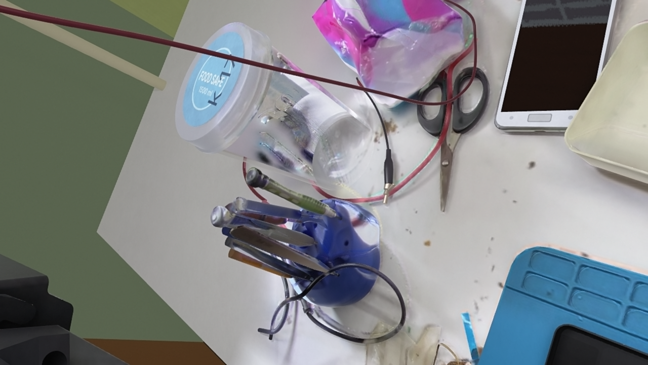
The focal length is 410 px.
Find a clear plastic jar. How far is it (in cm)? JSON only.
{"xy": [289, 136], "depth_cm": 33.2}
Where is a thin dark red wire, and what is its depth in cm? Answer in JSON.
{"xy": [107, 30], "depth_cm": 16.0}
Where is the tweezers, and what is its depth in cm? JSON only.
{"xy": [248, 232], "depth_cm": 24.7}
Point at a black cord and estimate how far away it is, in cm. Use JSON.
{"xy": [404, 313], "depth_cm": 31.8}
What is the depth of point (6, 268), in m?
0.170
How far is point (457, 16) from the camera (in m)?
0.334
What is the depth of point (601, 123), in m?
0.268
